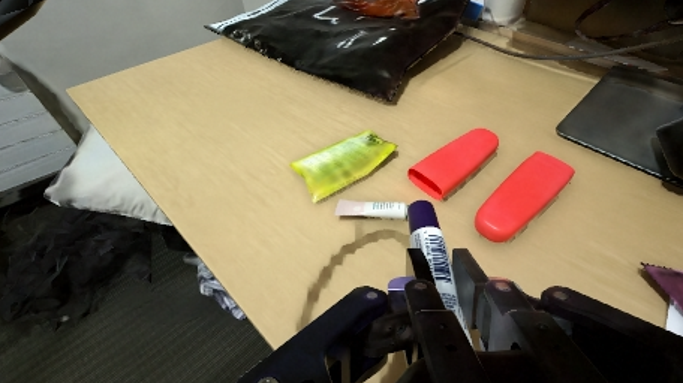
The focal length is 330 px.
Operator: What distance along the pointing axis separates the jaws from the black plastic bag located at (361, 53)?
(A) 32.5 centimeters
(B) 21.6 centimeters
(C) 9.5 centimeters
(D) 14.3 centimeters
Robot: A
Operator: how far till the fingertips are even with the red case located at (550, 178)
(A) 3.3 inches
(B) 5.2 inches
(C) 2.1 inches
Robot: B
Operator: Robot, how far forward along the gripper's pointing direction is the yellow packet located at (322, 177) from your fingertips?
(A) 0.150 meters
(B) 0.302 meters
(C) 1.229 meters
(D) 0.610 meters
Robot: A
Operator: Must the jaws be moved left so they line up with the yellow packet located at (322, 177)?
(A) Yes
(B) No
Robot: A
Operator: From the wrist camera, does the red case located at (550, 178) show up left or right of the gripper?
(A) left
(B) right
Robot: B
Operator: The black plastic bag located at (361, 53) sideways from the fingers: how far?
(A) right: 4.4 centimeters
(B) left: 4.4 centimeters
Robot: B
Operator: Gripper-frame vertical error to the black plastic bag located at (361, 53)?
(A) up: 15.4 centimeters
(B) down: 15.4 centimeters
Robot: A
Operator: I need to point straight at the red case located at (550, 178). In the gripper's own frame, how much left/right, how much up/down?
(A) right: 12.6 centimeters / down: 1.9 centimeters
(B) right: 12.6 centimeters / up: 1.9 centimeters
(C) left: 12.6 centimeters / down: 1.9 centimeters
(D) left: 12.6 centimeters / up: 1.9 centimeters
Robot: B
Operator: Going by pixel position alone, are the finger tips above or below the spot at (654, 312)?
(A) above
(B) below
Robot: A
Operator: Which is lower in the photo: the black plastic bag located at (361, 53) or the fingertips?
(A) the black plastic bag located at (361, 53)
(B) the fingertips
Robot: B
